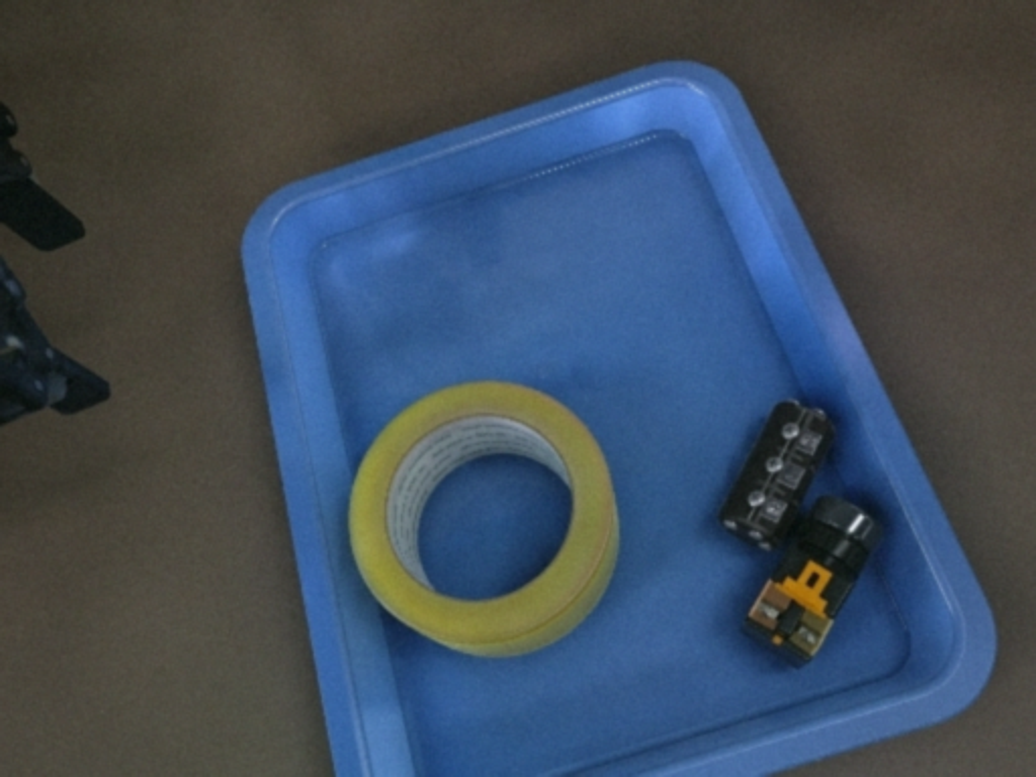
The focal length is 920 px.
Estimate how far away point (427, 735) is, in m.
0.395
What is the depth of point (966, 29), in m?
0.493
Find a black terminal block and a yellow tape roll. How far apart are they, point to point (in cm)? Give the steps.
Black terminal block: at (761, 492), depth: about 38.1 cm
Yellow tape roll: at (535, 614), depth: about 35.7 cm
Difference in the image plane: about 10.4 cm
Depth difference = 38.1 - 35.7 = 2.4 cm
Distance = sqrt(difference in the image plane^2 + depth difference^2) = sqrt(10.4^2 + 2.4^2) = 10.7 cm
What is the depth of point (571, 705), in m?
0.391
